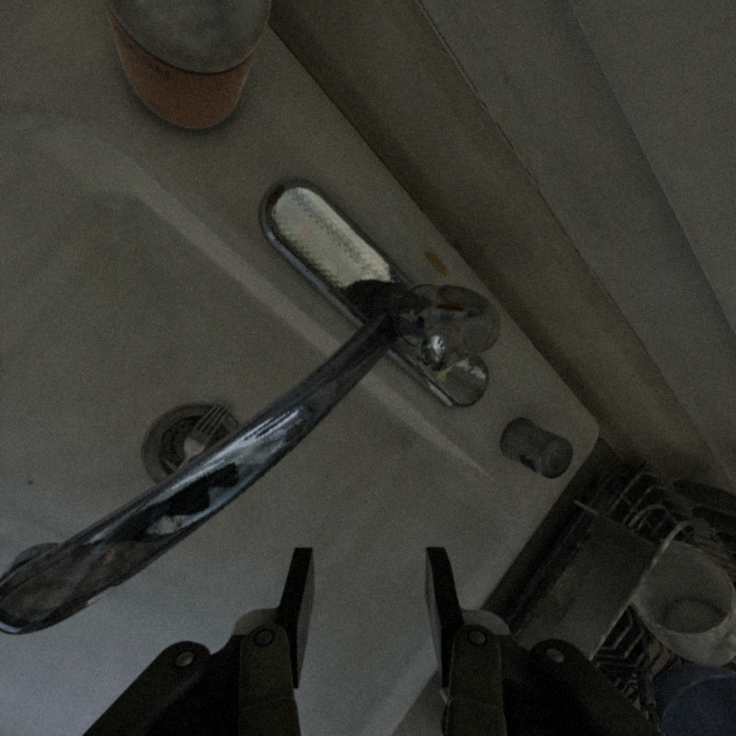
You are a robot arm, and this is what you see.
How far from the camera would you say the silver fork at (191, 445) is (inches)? 19.8 inches
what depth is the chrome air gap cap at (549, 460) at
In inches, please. 15.0 inches
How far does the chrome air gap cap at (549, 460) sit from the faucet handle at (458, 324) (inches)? 10.5 inches
